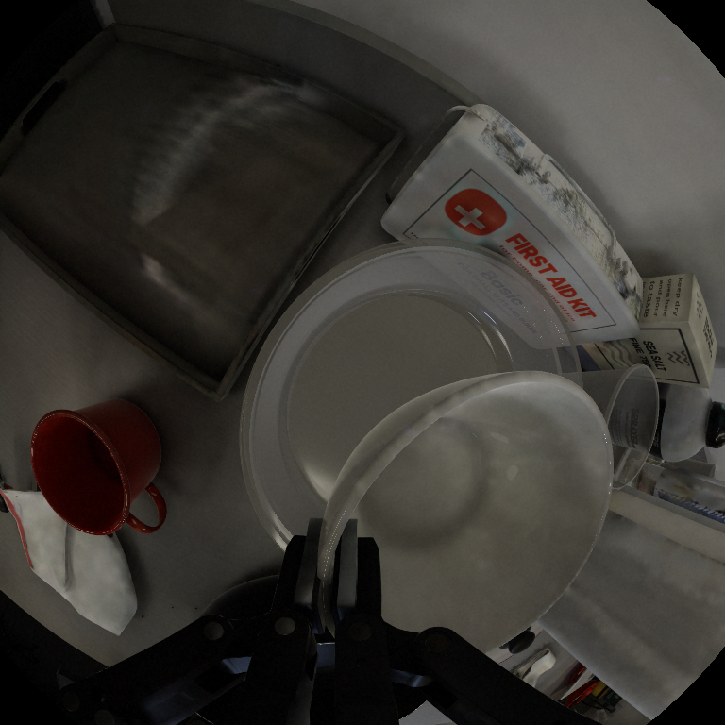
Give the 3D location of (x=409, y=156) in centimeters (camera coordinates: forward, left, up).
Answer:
(25.2, -4.4, 19.3)

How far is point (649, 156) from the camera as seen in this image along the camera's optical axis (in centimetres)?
11.6

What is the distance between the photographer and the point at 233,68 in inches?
7.88

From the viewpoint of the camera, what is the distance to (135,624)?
0.709 feet

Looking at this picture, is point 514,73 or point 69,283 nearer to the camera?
point 514,73

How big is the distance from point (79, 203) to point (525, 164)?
1.179ft

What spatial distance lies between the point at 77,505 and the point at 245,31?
0.411m

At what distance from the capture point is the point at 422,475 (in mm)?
156

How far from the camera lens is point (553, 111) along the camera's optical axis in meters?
0.141

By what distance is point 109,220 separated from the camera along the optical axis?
19.5cm

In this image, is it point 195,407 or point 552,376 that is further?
point 195,407

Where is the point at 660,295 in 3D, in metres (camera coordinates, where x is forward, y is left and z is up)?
(0.168, -0.235, 0.053)

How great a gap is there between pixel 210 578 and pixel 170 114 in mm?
452

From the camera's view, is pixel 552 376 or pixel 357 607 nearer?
pixel 357 607

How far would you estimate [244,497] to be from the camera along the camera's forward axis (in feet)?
0.800

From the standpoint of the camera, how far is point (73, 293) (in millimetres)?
167

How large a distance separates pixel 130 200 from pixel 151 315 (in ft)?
0.358
